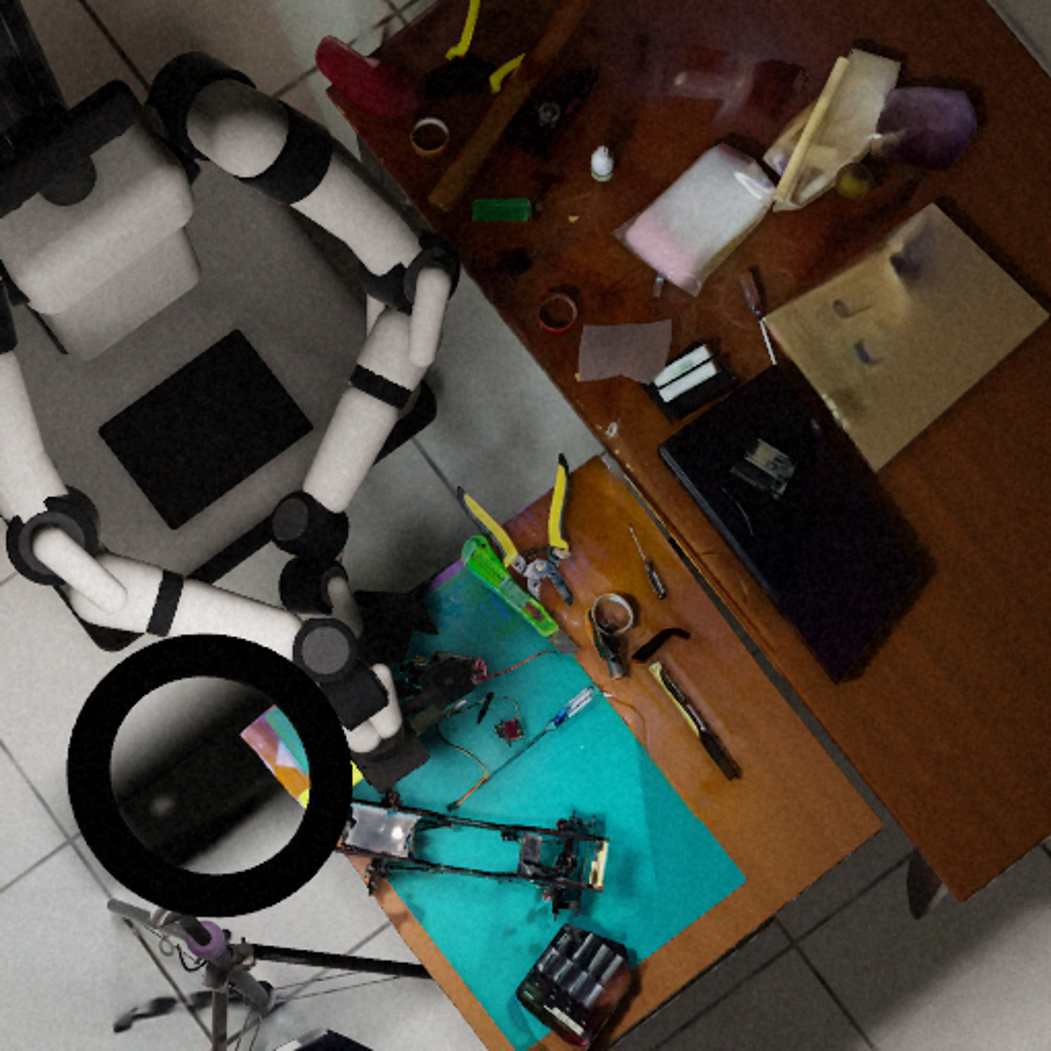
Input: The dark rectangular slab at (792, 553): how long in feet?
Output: About 1.0 feet
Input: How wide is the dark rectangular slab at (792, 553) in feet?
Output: About 0.5 feet
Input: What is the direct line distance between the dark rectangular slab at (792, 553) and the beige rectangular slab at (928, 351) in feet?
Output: About 0.9 feet
